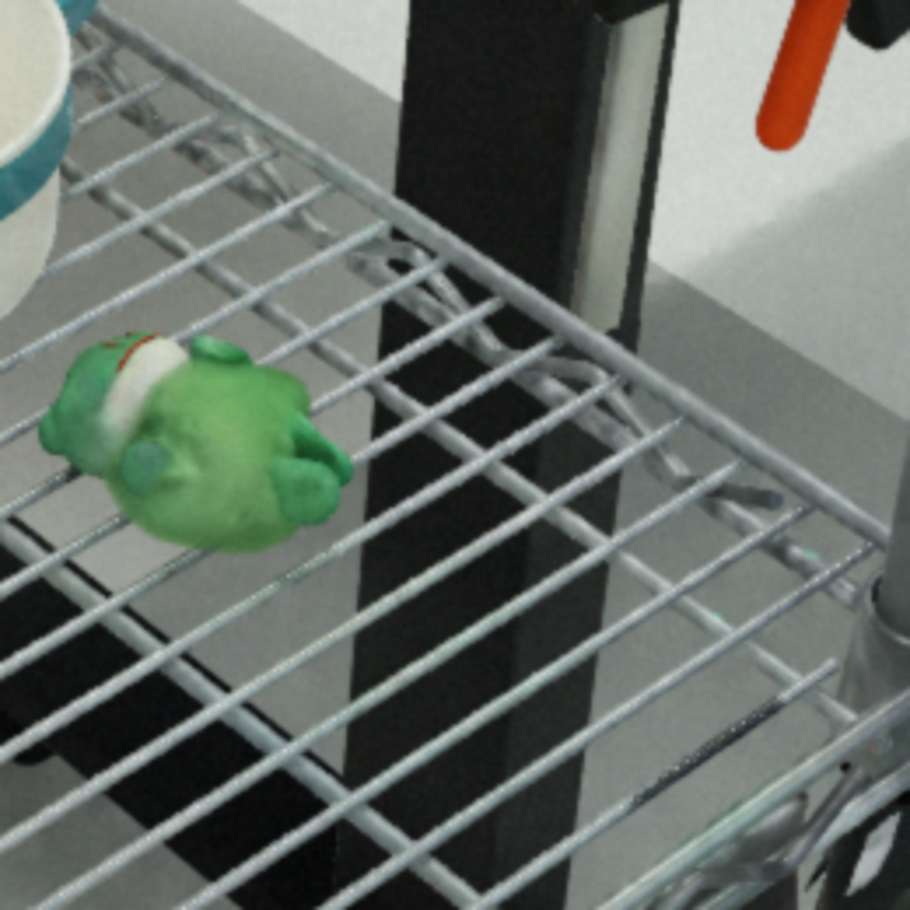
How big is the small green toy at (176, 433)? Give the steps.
True size ≈ 7.2 cm
Endpoints: (66, 378), (335, 512)
Apparent size = √((335 − 66)² + (512 − 378)²) = 301 px
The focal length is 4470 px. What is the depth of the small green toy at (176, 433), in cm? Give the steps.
Distance = focal length × true size / apparent size = 4470 × 7.2 / 301 = 106.9 cm
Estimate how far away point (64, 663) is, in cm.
190.6
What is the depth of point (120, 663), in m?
1.906
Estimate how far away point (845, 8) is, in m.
1.335
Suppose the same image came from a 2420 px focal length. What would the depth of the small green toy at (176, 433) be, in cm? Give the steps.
Distance = focal length × true size / apparent size = 2420 × 7.2 / 301 = 57.9 cm
